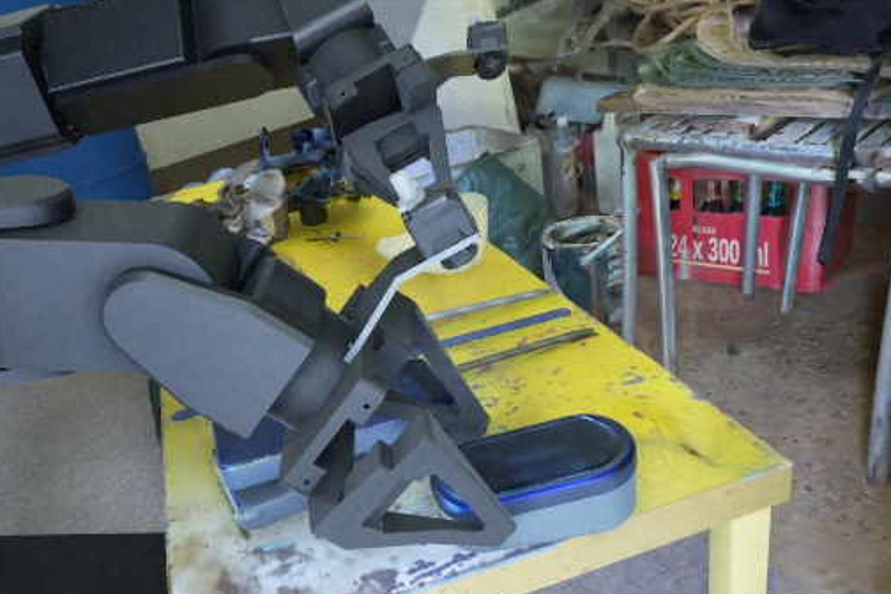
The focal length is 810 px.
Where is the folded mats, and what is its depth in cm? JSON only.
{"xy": [794, 82], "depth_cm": 98.9}
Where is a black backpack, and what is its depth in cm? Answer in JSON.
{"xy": [838, 15], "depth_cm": 94.1}
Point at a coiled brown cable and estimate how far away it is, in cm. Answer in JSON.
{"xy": [649, 4], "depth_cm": 186.1}
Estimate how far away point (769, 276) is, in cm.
164.1
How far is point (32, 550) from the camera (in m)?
0.88
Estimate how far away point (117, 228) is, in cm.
32.6
